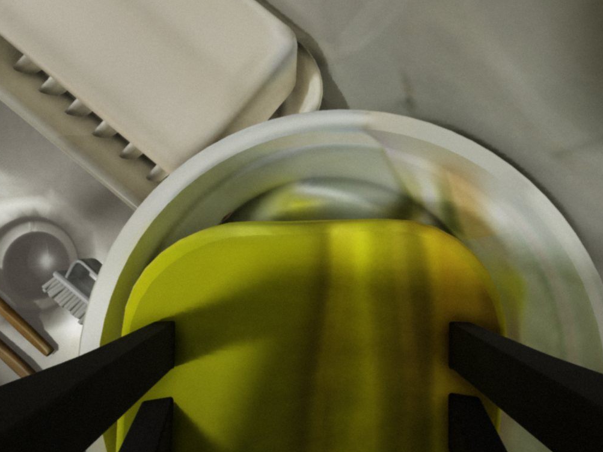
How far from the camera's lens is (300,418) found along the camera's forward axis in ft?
0.257

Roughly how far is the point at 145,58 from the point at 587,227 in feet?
0.436

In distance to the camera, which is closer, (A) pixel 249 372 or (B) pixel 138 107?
(A) pixel 249 372

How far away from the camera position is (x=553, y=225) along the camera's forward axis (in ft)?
0.279

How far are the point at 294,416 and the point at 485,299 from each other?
4.9 cm

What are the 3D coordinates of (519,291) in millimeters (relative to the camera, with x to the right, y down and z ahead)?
(65, 20, 105)

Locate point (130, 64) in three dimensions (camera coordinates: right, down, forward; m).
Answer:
(-0.049, -0.046, 0.100)

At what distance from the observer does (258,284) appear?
0.255 feet

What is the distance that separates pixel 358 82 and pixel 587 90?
6.7 centimetres

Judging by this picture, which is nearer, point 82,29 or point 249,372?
point 249,372

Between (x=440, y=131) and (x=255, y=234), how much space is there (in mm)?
51

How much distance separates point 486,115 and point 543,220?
0.029m

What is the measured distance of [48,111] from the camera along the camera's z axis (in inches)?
4.96

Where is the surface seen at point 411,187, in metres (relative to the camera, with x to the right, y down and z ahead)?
(0.035, -0.012, 0.112)

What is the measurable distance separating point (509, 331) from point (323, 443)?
0.071 m

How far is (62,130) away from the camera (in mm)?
122

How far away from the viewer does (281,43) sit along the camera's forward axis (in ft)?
0.332

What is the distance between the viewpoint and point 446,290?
0.247 feet

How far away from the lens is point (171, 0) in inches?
3.98

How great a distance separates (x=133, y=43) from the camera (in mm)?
100

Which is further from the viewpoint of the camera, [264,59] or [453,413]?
[264,59]
